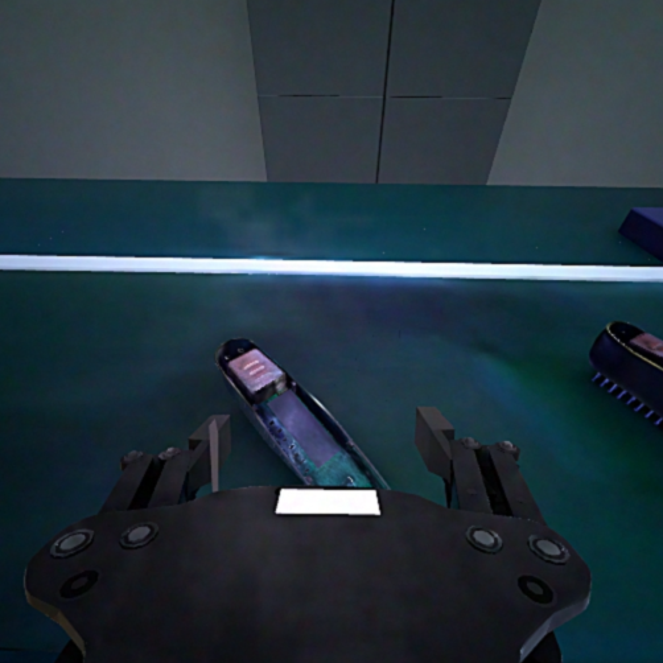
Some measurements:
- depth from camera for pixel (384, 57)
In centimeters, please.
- 83.7 cm
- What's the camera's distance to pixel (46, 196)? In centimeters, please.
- 68.9 cm
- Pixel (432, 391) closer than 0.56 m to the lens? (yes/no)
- yes
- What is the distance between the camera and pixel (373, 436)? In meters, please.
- 0.277 m
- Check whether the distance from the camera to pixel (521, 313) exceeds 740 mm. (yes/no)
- no
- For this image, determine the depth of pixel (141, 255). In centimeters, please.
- 50.1 cm
